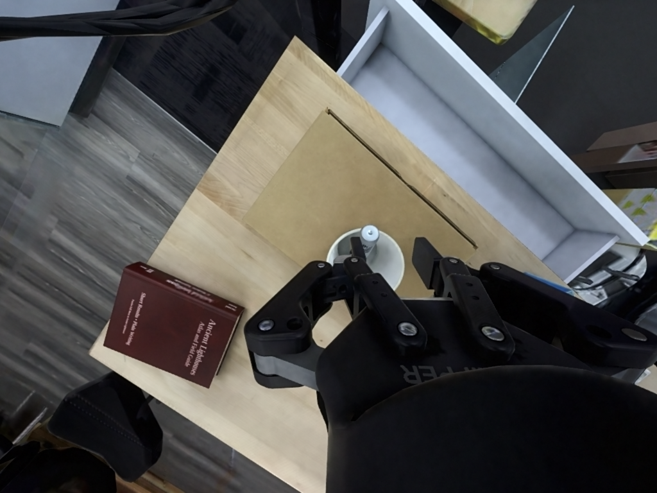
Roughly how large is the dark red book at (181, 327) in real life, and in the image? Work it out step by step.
True size ~ 24.9 cm
Opposite edges: (114, 300), (229, 347)
Size in pixels = sqrt((229 - 114)**2 + (347 - 300)**2) = 124 px
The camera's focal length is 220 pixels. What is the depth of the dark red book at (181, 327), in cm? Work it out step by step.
Distance = focal length * true size / size in pixels = 220 * 24.9 / 124 = 44.2 cm
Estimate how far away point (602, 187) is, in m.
1.209
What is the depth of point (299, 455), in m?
0.566
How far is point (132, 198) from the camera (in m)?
1.335
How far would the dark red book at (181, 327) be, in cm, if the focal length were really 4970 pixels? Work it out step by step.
Distance = focal length * true size / size in pixels = 4970 * 24.9 / 124 = 998.0 cm
